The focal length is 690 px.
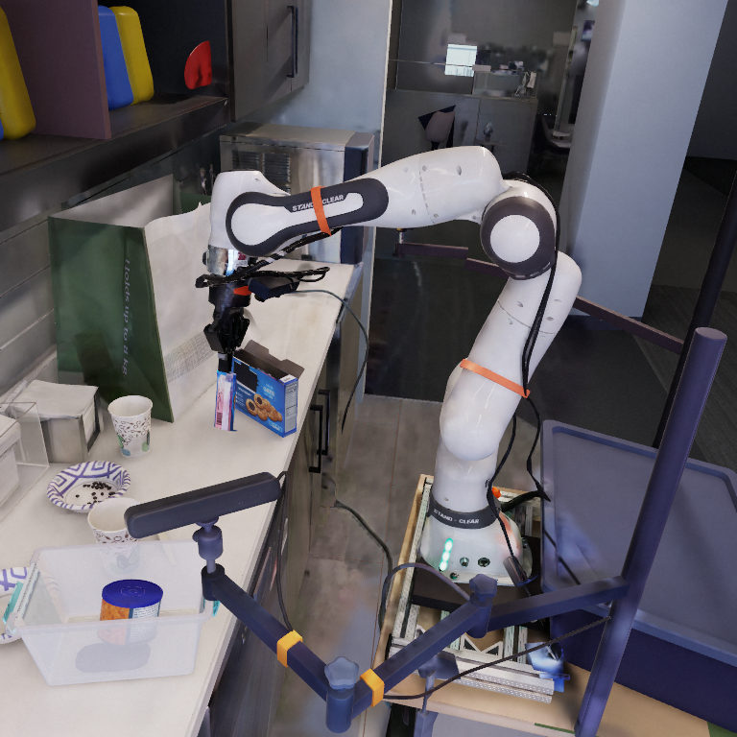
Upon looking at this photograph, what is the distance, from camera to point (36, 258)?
5.038 ft

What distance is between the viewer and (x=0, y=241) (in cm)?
139.5

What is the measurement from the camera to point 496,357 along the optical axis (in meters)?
1.10

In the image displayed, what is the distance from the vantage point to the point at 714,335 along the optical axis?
759 millimetres

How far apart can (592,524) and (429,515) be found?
0.973 ft

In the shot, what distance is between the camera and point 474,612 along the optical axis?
2.672ft

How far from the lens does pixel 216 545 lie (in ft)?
2.58

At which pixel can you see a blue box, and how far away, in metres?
(257, 394), 1.587 metres

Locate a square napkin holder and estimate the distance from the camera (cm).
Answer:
(59, 449), 141.8 cm

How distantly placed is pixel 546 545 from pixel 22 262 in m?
1.22

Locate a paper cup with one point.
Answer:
[122, 410]

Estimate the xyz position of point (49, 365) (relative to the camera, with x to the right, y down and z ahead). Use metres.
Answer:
(-0.744, -0.008, 1.599)

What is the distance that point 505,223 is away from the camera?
37.75 inches

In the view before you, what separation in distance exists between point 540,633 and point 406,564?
10.85 inches

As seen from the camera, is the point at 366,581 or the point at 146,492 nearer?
the point at 146,492

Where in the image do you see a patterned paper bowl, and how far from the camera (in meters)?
[72,477], 1.362 meters

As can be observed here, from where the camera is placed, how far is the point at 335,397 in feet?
7.70

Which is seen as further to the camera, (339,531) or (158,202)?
(339,531)

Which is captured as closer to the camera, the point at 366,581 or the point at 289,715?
the point at 289,715

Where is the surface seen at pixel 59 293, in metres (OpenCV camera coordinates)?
(-0.687, -0.168, 1.526)

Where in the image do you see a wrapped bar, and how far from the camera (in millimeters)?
(225,411), 1267 millimeters

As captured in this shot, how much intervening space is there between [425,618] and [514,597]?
0.17 m
